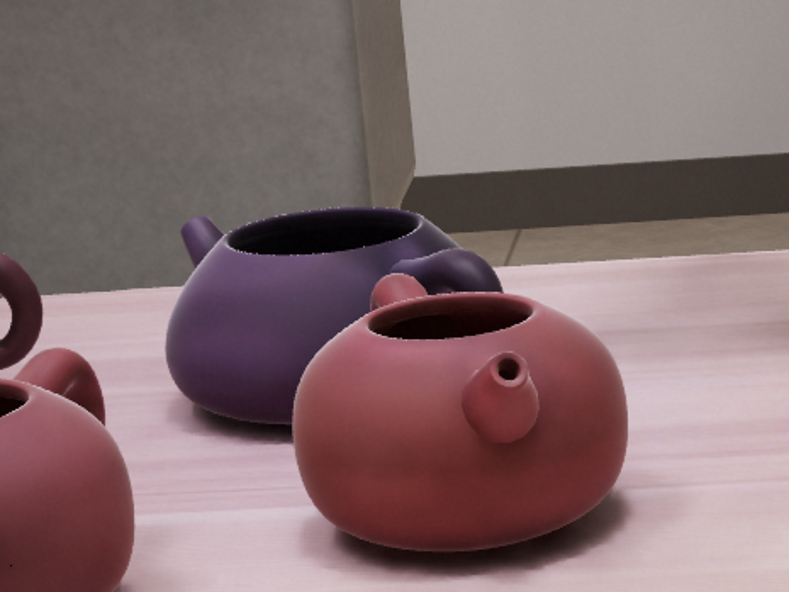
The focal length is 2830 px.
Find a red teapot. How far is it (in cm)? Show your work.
Pixel: (457, 397)
Opposite edges: (296, 391), (626, 452)
Size in the image = √((626 − 296)² + (452 − 391)²) = 336 px
Real size ≈ 8.0 cm
Distance from the camera = focal length × real size ÷ size in the image = 2830 × 8.0 ÷ 336 = 67.4 cm
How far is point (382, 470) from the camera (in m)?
0.655
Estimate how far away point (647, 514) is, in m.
0.690
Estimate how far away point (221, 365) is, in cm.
77.4
